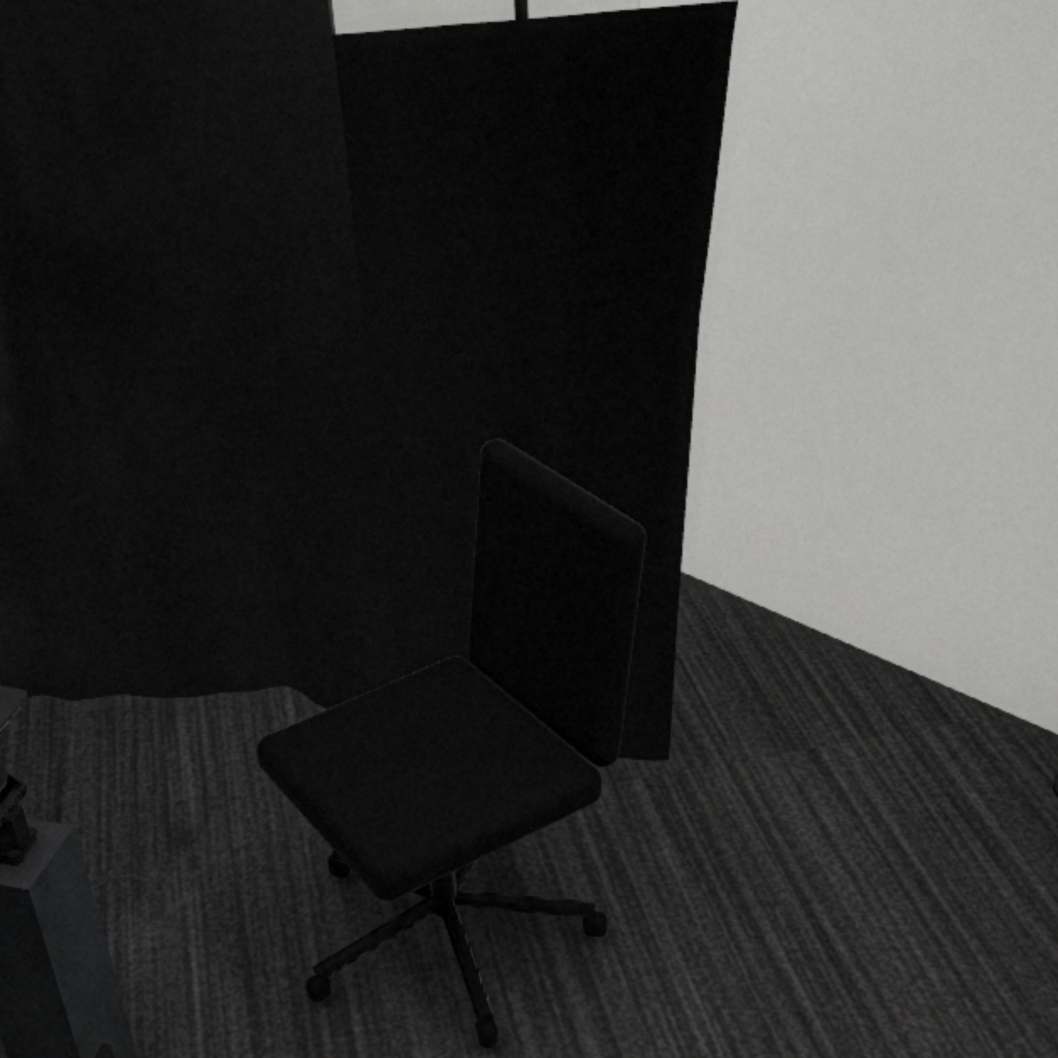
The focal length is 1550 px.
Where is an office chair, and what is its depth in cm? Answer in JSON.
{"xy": [376, 784], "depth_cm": 275.5}
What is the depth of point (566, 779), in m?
2.72
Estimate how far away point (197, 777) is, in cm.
357.6
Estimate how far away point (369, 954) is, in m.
3.06
